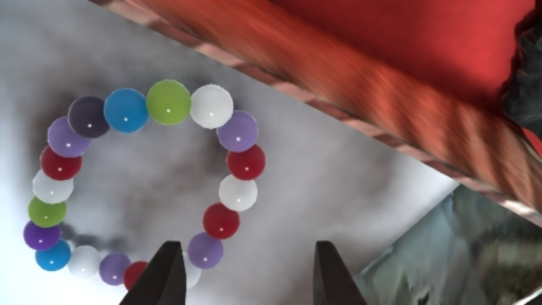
<question>The multicolour round bead bracelet at column 210, row 100 — depth?
Options: 23 centimeters | 11 centimeters</question>
<answer>11 centimeters</answer>
<question>20 centimeters — is the spot at column 179, row 294 closer than that to the camera?
Options: Yes | No</question>
<answer>Yes</answer>
<question>how far away is the spot at column 306, row 123 from the camera in this shot
Options: 13 centimeters | 19 centimeters</question>
<answer>13 centimeters</answer>
<question>How far does the spot at column 323, row 121 sit from the multicolour round bead bracelet at column 210, row 100?
Options: 1 centimeter | 7 centimeters | 14 centimeters | 3 centimeters</question>
<answer>3 centimeters</answer>
<question>For this image, determine the depth of the spot at column 90, row 99.
Options: 23 centimeters | 6 centimeters | 47 centimeters | 12 centimeters</question>
<answer>12 centimeters</answer>
<question>At what distance from the camera does the spot at column 337, row 164 appear?
Options: 7 centimeters | 3 centimeters | 29 centimeters | 14 centimeters</question>
<answer>14 centimeters</answer>
<question>What's the distance to the spot at column 323, row 121 from the camera position?
Options: 21 centimeters | 8 centimeters | 13 centimeters</question>
<answer>13 centimeters</answer>
